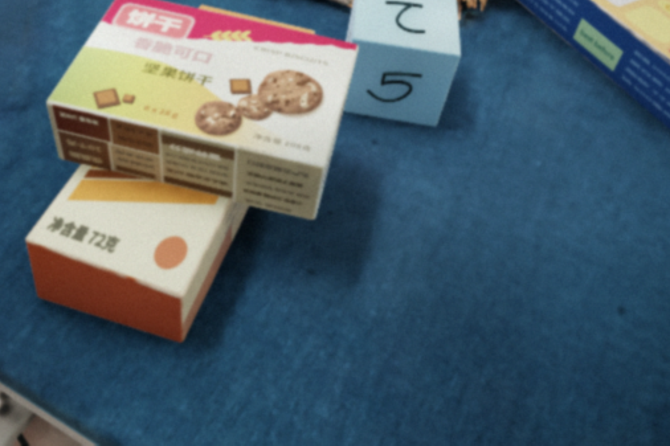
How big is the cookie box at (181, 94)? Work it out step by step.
Actual size ≈ 15.0 cm
Opposite edges: (69, 67), (337, 133)
Apparent size = √((337 - 69)² + (133 - 67)²) = 276 px
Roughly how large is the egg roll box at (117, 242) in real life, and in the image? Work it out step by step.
Actual size ≈ 9.9 cm
Opposite edges: (39, 218), (215, 274)
Apparent size = √((215 - 39)² + (274 - 218)²) = 185 px
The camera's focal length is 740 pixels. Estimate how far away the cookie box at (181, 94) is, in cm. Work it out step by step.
Depth = focal length · actual size / apparent size = 740 · 15.0 / 276 = 40.2 cm
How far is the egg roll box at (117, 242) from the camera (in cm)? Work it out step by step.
Depth = focal length · actual size / apparent size = 740 · 9.9 / 185 = 39.6 cm
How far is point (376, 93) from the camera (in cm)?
51.1
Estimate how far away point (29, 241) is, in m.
0.38
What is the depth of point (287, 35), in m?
0.43
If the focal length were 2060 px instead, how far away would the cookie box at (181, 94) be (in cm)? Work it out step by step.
Depth = focal length · actual size / apparent size = 2060 · 15.0 / 276 = 112.0 cm
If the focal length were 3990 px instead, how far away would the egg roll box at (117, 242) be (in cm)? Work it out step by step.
Depth = focal length · actual size / apparent size = 3990 · 9.9 / 185 = 213.5 cm
